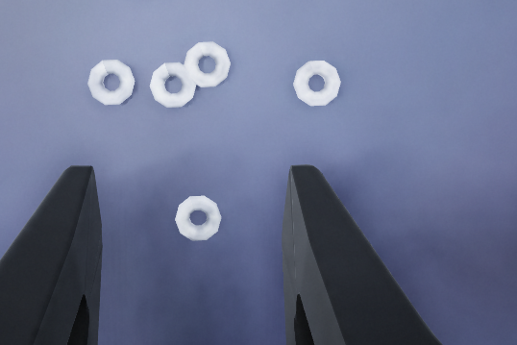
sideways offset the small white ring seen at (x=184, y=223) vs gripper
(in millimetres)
1 millimetre to the left
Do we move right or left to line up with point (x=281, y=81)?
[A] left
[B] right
B
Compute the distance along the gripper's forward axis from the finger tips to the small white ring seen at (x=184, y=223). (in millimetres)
6 millimetres
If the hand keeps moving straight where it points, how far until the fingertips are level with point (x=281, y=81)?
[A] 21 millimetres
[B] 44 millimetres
A
